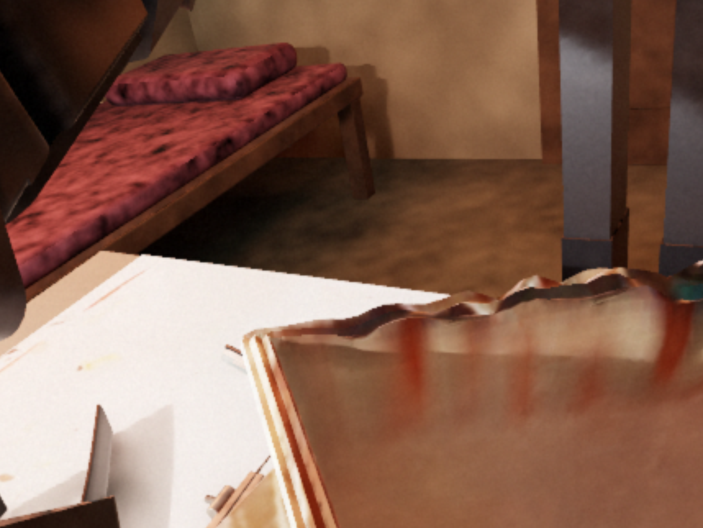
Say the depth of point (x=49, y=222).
1509 millimeters
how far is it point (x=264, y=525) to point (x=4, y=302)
124 millimeters
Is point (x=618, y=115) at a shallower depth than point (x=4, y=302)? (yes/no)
no
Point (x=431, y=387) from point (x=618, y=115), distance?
684 millimeters
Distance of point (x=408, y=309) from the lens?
105 millimeters
